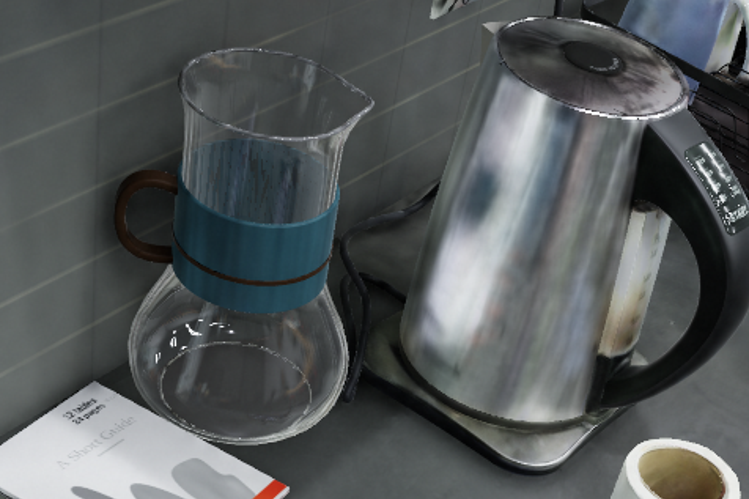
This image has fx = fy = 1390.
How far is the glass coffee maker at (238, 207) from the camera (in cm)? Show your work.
Physical size ≈ 22.4 cm
Edges: (215, 440), (254, 47)
Size in pixels = √((254 − 215)² + (440 − 47)²) = 395 px
Distance from the camera = focal length × physical size ÷ size in pixels = 1390 × 22.4 ÷ 395 = 78.8 cm
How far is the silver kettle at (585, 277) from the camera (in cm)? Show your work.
Physical size ≈ 24.5 cm
Edges: (544, 429), (650, 45)
Size in pixels = √((650 − 544)² + (429 − 45)²) = 398 px
Distance from the camera = focal length × physical size ÷ size in pixels = 1390 × 24.5 ÷ 398 = 85.6 cm
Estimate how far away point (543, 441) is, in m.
0.90
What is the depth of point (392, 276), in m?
1.01
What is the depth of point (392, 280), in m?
1.01
